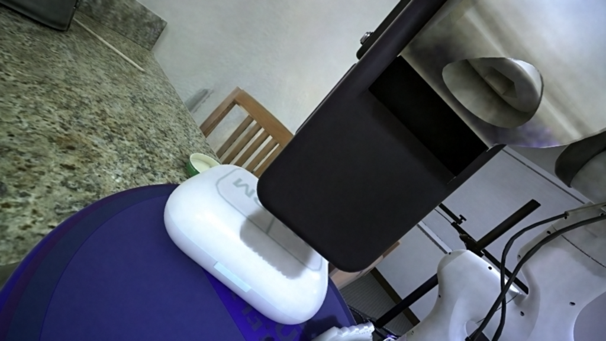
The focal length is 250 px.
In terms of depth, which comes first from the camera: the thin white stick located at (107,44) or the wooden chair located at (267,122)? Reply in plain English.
From the camera's viewpoint, the closer of the thin white stick located at (107,44) and the wooden chair located at (267,122) is the thin white stick.
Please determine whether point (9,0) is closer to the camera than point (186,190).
no
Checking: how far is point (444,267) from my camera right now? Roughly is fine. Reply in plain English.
The camera depth at point (444,267) is 55 centimetres.
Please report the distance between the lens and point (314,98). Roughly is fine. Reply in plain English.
From where the picture was taken, point (314,98) is about 144 centimetres away.
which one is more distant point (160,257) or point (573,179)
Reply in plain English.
Between point (573,179) and point (160,257), the one that lies farther from the camera is point (573,179).
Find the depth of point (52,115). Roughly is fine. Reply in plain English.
Point (52,115) has a depth from the camera of 32 centimetres.
